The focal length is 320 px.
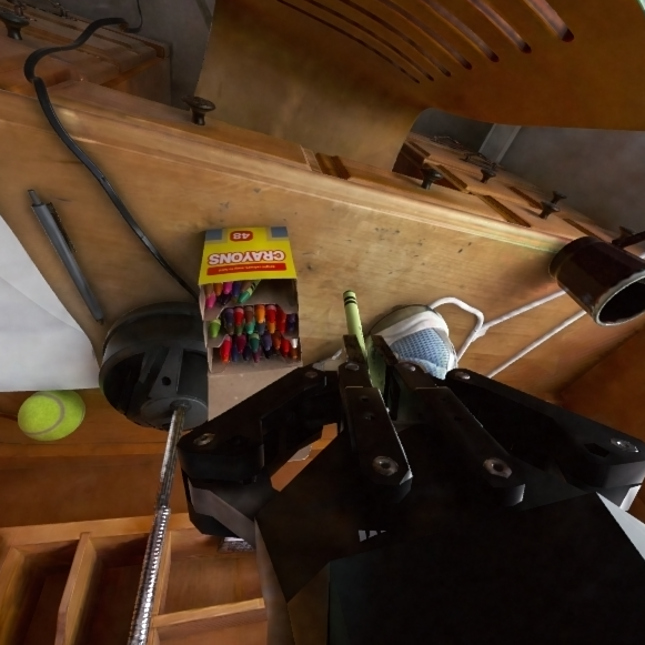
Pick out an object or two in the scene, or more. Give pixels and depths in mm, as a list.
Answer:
- dark brown mug (615, 296): 377 mm
- black desk lamp (168, 336): 306 mm
- tennis ball (59, 420): 357 mm
- dark grey pen (61, 245): 269 mm

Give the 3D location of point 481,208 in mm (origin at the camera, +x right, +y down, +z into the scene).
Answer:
(202, -146, 414)

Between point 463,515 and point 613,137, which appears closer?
point 463,515

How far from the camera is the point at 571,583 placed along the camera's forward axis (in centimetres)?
3.5

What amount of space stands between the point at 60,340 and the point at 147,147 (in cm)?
23.3

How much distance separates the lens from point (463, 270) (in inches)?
15.08

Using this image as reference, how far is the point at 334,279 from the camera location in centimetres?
35.7

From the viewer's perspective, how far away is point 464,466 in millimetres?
75

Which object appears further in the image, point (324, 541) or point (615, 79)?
point (615, 79)

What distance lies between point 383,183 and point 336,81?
0.948ft

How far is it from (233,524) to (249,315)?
0.176 metres

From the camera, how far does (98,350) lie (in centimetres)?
36.4

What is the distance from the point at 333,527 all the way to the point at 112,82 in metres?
0.589

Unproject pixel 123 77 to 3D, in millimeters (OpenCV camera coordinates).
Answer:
(-294, -361, 470)

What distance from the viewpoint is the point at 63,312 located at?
30.9 centimetres

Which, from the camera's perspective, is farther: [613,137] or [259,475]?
[613,137]

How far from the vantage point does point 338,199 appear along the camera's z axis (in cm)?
29.8

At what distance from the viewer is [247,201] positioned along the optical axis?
28.2 cm
